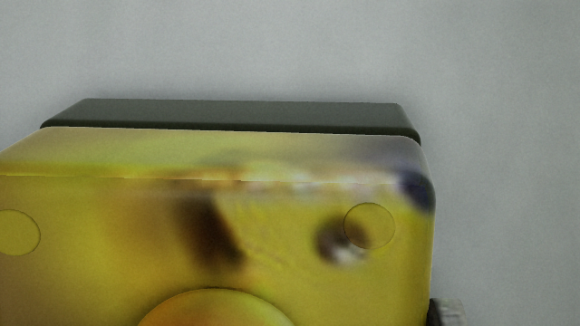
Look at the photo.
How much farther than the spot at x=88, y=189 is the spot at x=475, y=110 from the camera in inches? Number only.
2.3
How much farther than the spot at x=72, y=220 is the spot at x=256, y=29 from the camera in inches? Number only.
2.1
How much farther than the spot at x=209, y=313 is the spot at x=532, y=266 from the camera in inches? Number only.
2.9
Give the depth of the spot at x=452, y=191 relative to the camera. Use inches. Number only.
6.4
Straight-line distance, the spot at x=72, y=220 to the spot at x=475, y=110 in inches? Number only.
3.9
